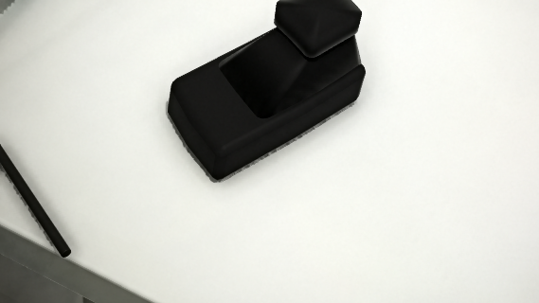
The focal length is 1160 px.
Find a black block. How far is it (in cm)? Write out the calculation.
Location: (298, 54)
Opposite edges: (180, 134), (358, 25)
Size in the image = √((358 − 180)² + (134 − 25)²) = 209 px
True size ≈ 12.1 cm
Distance = focal length × true size / size in the image = 1160 × 12.1 / 209 = 67.2 cm
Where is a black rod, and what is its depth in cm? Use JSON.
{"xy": [65, 253], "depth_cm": 61.9}
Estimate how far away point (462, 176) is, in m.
0.669
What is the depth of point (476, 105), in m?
0.703
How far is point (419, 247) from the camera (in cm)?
63.6
